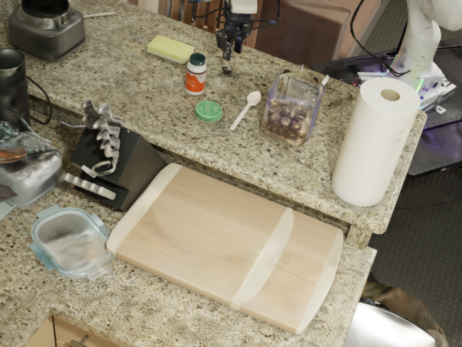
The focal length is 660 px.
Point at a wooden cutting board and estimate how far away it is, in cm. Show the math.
Location: (236, 226)
Opposite edges: (132, 204), (330, 287)
Apparent span = √((330 - 132)² + (287 - 204)²) = 215 px
Actual span ≈ 49.8 cm
Distance = focal length · actual span / apparent span = 660 · 49.8 / 215 = 152.9 cm
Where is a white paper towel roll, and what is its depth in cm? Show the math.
Location: (369, 138)
Opposite edges: (354, 204), (395, 79)
Apparent span = √((395 - 354)² + (204 - 79)²) = 132 px
Actual span ≈ 30.7 cm
Distance = focal length · actual span / apparent span = 660 · 30.7 / 132 = 153.5 cm
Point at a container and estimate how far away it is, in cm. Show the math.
Location: (292, 121)
Opposite edges: (282, 142), (303, 64)
Apparent span = √((303 - 282)² + (142 - 64)²) = 81 px
Actual span ≈ 19.9 cm
Distance = focal length · actual span / apparent span = 660 · 19.9 / 81 = 162.1 cm
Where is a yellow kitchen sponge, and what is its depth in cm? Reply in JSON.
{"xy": [167, 45], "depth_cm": 185.3}
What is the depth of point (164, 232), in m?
1.506
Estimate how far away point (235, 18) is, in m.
1.685
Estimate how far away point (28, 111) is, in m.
1.664
